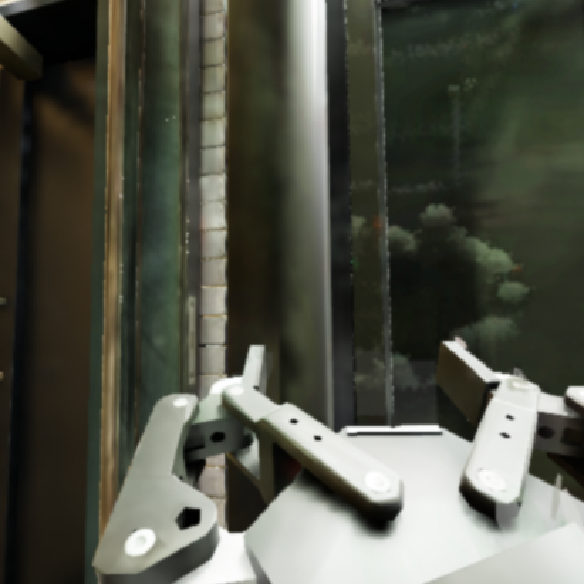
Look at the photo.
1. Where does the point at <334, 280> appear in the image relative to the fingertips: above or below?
above
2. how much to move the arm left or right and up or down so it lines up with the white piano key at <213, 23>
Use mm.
left 92, then up 217
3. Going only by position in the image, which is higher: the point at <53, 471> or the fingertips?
the fingertips
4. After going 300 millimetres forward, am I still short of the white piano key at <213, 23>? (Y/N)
N
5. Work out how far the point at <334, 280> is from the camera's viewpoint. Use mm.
544
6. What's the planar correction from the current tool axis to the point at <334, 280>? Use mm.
right 54, then down 50
